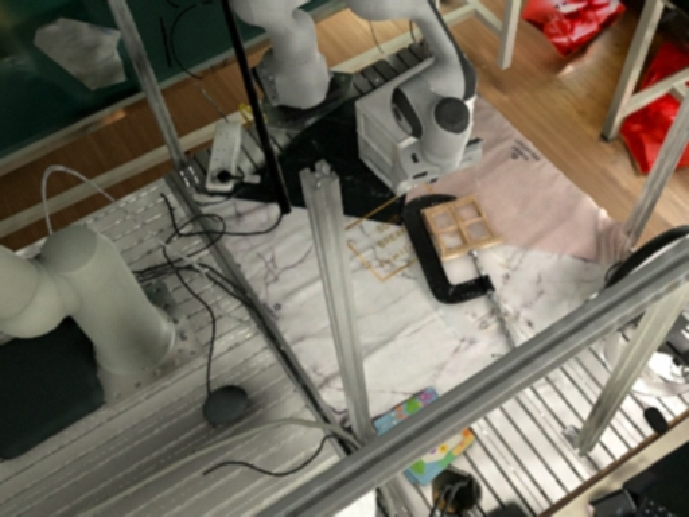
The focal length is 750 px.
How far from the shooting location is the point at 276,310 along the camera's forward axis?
1.70m

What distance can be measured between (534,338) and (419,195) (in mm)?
1163

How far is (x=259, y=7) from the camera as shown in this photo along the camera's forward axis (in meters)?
1.63

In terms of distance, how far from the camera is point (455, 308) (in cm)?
166.9

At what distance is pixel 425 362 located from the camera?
5.271 feet

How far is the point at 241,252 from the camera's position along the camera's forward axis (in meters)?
1.78

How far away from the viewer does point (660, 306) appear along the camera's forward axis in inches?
39.45

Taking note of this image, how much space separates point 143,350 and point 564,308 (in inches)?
35.70

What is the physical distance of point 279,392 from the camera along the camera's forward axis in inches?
59.91

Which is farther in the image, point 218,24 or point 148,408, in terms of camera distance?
point 218,24

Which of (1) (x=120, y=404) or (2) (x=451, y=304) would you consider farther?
(2) (x=451, y=304)

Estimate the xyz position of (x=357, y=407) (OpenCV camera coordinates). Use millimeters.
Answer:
(22, 258, 1293)

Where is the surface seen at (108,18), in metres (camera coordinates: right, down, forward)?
(-0.709, -0.721, 2.241)

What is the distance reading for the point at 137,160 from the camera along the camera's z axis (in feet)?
8.89

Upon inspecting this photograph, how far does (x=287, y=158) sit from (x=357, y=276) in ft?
1.30

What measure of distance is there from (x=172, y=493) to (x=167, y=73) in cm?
119.9

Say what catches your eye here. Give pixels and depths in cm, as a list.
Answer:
- crumpled paper [109, 59]: 211.6 cm
- white power strip [225, 152]: 190.8 cm

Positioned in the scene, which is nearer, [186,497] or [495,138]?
[186,497]
